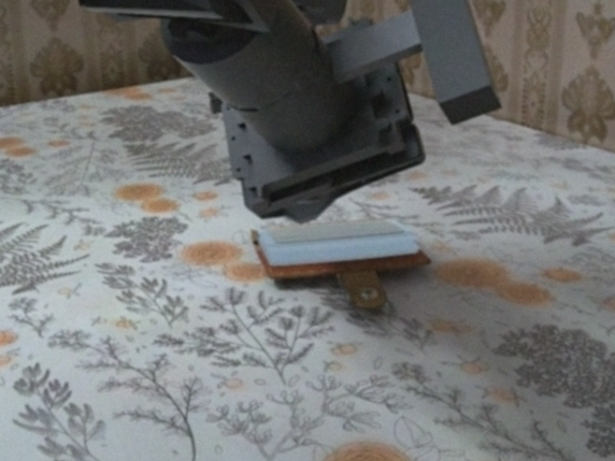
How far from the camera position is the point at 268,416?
473mm

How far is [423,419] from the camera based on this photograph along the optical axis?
18.50 inches

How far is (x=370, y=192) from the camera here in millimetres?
769

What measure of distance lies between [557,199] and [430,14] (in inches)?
12.48

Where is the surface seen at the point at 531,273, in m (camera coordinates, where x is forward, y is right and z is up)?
(0.623, 0.140, -0.027)

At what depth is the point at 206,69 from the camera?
42.7 centimetres

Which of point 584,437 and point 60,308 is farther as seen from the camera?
point 60,308

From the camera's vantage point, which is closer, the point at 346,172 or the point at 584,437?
the point at 584,437

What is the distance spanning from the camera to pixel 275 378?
1.660ft

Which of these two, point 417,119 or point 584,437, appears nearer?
point 584,437

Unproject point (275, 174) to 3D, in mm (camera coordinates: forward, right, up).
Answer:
(513, -17, 29)

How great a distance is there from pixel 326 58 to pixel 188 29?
0.271ft

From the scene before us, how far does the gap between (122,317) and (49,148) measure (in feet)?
1.23

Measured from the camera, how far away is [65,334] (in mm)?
553

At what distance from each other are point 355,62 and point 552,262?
0.761 feet

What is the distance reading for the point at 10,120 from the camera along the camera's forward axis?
3.271ft

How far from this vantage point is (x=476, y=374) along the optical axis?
0.51 meters
